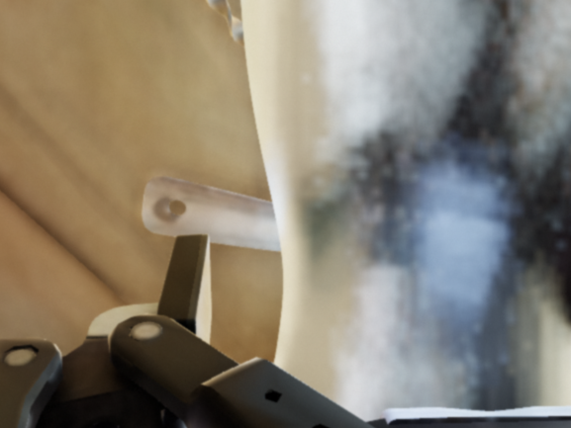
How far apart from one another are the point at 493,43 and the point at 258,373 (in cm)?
5.5

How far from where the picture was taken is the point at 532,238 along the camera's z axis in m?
0.116

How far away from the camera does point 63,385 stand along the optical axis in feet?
0.360

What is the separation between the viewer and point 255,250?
0.670 ft

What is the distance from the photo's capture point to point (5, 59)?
0.574 feet

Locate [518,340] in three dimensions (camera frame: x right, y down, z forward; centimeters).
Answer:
(4.2, 2.3, 13.0)

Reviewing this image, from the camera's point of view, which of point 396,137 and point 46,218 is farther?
point 46,218

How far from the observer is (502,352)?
131 mm

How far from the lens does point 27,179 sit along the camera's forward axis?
189 mm

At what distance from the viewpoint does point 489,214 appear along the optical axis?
112 millimetres

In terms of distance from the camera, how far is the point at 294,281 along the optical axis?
14.7cm

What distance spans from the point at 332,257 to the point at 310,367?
3.1 centimetres

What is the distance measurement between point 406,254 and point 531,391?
0.140ft

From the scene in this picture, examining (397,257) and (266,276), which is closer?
(397,257)

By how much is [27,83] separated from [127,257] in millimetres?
55

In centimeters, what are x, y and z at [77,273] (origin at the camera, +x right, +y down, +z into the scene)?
(-5.7, 1.6, 19.7)

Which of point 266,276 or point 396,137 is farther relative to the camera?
point 266,276
